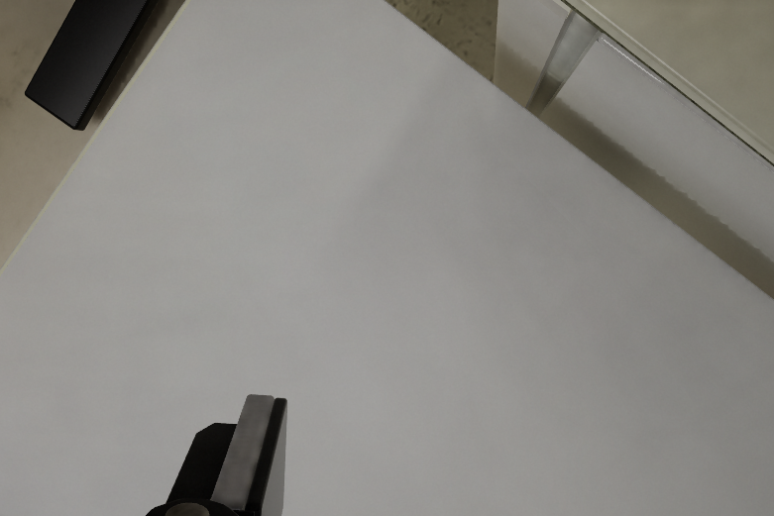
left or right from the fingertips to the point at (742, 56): Right.
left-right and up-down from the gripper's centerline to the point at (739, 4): 65 mm to the right; 74 mm up.
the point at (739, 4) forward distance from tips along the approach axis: 100 mm.
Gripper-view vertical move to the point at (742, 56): Up.
